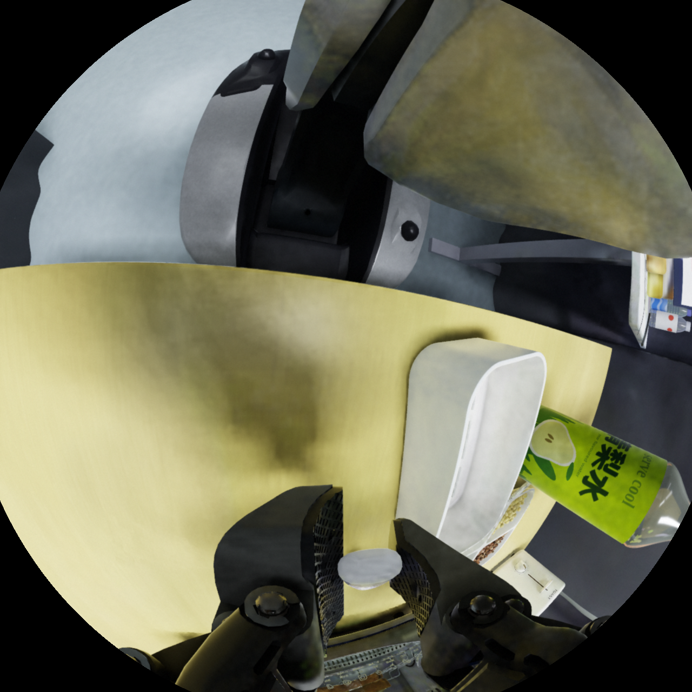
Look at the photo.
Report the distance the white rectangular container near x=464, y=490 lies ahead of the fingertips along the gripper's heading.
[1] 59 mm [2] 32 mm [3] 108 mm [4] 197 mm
[3] 108 mm
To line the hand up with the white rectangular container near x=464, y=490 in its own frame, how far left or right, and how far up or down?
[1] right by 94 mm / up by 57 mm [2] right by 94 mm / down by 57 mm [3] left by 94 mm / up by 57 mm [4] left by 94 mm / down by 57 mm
[2] right by 94 mm / down by 57 mm
